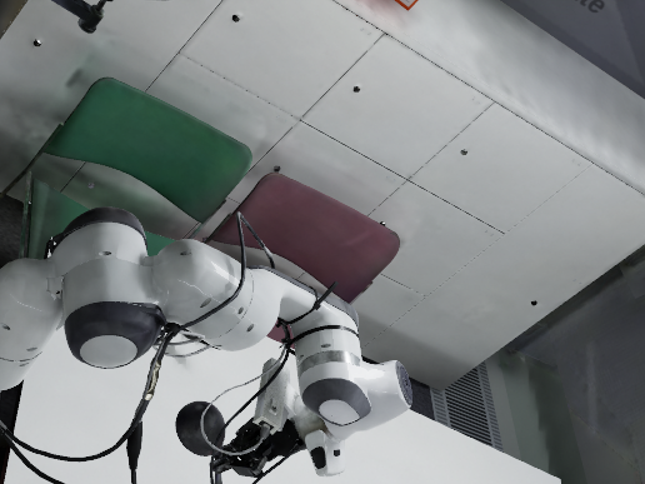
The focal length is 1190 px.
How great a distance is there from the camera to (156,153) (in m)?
3.046

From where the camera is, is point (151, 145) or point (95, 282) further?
point (151, 145)

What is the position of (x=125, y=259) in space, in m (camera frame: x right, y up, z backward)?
(-0.242, -0.022, -1.471)

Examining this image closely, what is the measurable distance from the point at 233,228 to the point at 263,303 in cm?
161.4

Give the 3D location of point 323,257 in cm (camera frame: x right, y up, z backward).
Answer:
(0.2, -4.1, -329.1)

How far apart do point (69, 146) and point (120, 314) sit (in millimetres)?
1627

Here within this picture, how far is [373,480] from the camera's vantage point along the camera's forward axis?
8.789 feet

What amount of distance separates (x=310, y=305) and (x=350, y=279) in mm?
1610

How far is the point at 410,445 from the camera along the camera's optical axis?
283.3 centimetres

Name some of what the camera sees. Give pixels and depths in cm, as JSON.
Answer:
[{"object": "plum chair", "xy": [285, 203], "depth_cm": 311.6}, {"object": "green chair", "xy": [100, 119], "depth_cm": 291.8}]

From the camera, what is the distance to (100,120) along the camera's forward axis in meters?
2.921

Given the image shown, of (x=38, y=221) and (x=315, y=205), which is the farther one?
(x=315, y=205)

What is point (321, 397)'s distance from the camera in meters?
1.686

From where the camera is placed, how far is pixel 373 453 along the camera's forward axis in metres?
2.732

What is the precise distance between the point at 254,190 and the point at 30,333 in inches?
63.63

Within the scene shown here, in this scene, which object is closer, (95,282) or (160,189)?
(95,282)

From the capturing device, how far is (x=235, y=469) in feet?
6.052

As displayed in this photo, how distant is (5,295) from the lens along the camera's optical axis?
145.1 cm
